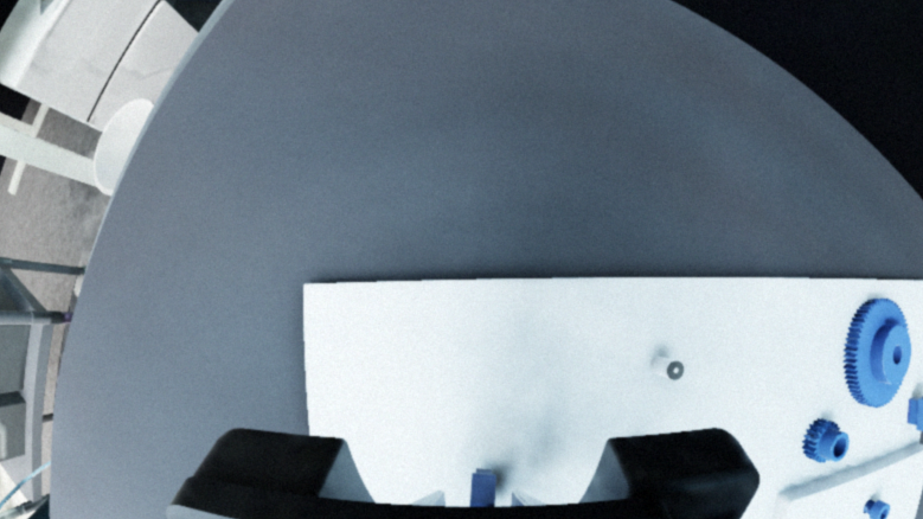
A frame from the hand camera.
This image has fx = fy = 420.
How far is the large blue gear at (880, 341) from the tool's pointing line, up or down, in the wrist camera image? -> 52 mm up
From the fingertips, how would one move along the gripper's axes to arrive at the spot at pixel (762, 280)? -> 136 mm right, 73 mm up and 52 mm forward
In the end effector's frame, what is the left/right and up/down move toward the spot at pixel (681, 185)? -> 95 mm right and 110 mm up
